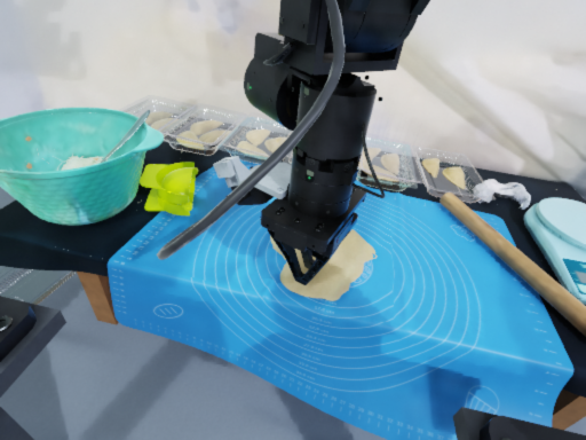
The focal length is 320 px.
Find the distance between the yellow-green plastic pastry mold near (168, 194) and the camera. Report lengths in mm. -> The camera is 432 millimeters from the yellow-green plastic pastry mold near (168, 194).
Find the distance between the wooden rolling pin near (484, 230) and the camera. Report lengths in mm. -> The camera is 470 millimeters from the wooden rolling pin near (484, 230).
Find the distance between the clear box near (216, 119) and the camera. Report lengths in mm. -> The camera is 695 millimeters from the clear box near (216, 119).
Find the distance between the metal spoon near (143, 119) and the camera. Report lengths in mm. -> The camera is 440 millimeters from the metal spoon near (143, 119).
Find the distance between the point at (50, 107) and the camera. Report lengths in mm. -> The camera is 809 millimeters from the point at (50, 107).
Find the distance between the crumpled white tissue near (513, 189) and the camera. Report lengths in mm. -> The camera is 583 millimeters from the crumpled white tissue near (513, 189).
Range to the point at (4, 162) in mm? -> 398 millimeters, roughly.
